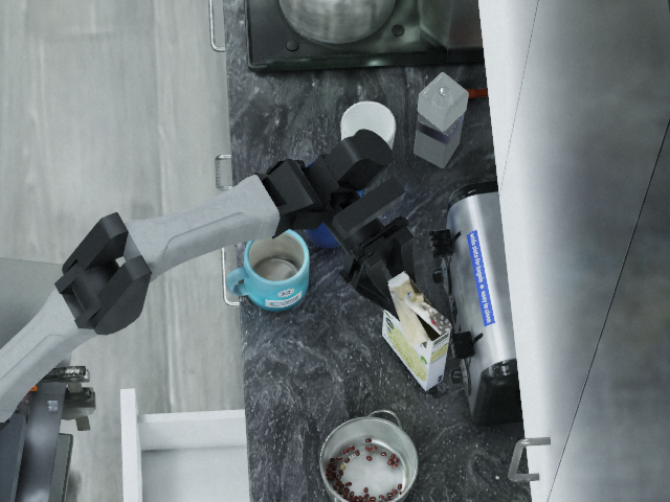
The distance from the camera to the teal mug at (x=284, y=276) is 3.1 metres.
Measured in 3D, the distance from the cardboard box at (x=429, y=354) to the teal mug at (x=284, y=276) is 0.3 metres.
The estimated distance from the square salt mill at (x=426, y=137) to the silver pot at (x=339, y=437) is 0.4 metres.
